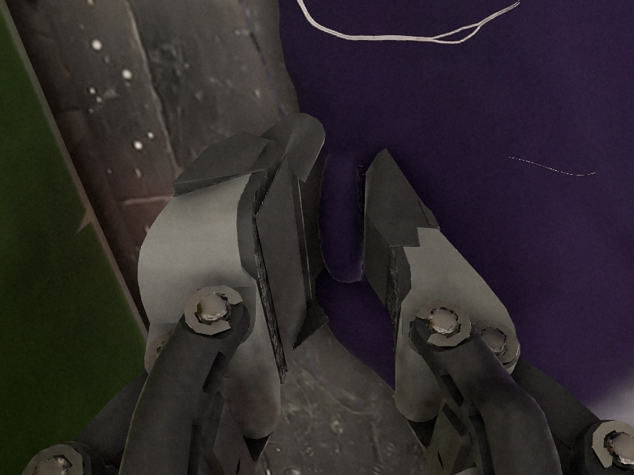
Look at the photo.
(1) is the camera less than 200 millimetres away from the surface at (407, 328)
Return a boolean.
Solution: True
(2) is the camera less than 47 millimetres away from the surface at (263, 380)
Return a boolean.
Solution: False
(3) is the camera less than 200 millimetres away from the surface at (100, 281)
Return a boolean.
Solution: True
